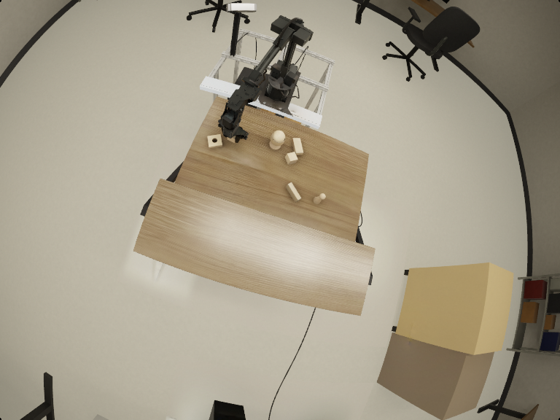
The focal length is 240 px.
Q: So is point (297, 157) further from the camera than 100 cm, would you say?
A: No
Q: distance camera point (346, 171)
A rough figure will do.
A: 85 cm
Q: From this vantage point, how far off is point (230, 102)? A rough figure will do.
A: 56 cm
